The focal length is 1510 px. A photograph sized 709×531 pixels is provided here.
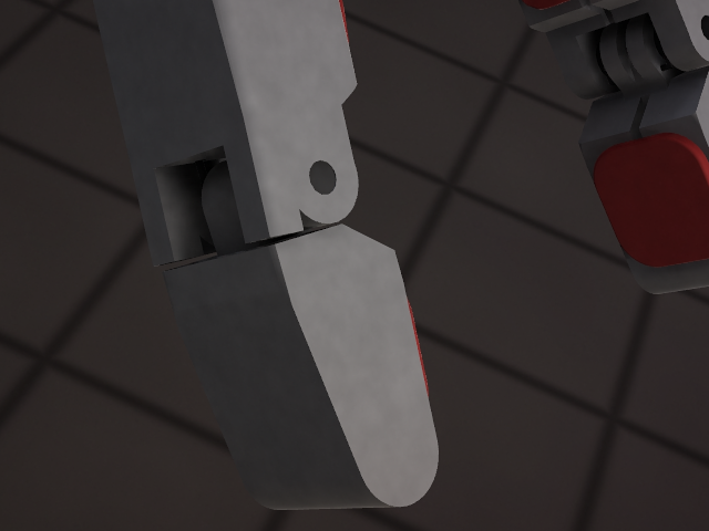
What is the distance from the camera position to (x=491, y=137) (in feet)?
5.77

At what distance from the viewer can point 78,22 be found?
1.70m

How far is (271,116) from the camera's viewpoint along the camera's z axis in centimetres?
25.2

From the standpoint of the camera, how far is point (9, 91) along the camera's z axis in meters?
1.58

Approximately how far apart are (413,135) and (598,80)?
1367mm

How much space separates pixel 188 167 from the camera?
27.6cm

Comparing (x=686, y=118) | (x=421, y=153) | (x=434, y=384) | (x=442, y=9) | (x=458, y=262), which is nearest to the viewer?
(x=686, y=118)

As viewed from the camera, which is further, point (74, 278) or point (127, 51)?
point (74, 278)

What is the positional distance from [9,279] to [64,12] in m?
0.45

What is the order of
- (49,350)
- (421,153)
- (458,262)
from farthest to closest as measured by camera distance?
(421,153) > (458,262) > (49,350)

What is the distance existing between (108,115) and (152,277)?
0.802 feet

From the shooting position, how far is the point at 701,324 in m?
1.61

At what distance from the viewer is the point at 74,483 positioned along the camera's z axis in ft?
4.03

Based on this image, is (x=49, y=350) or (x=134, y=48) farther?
(x=49, y=350)

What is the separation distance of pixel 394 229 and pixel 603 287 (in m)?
0.23

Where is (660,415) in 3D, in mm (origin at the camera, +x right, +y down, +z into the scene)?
(300, 147, 1483)

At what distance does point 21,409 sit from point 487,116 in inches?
29.20

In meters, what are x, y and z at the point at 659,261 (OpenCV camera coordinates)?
(0.071, -0.001, 0.354)

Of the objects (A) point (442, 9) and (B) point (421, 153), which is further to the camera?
(A) point (442, 9)

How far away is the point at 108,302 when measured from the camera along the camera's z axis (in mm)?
1389

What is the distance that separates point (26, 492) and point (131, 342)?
0.656 feet

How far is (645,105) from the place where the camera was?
351mm

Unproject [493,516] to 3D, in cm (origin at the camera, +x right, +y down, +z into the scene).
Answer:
(12.2, 22.0, 132.6)
